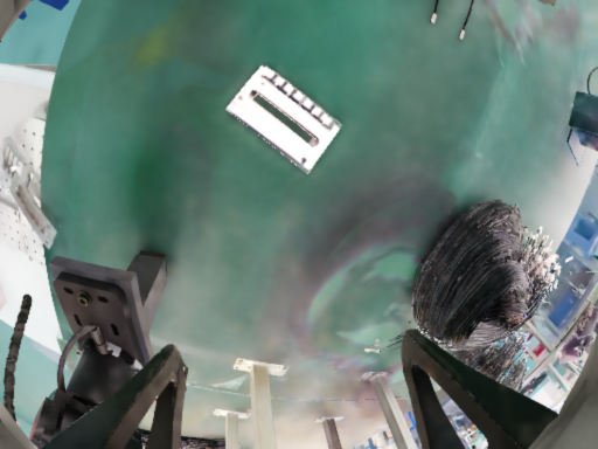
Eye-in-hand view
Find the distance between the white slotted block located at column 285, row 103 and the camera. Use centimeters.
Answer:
I'd say 26.2cm.
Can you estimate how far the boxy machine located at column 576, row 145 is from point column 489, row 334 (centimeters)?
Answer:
I get 53.7cm.
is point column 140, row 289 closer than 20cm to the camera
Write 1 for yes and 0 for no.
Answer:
0
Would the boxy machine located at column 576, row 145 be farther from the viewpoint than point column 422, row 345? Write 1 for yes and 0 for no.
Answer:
1
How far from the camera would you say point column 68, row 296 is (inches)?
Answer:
Roughly 5.8in from the viewpoint.
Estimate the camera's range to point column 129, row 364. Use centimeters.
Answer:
Depth: 17.7cm.
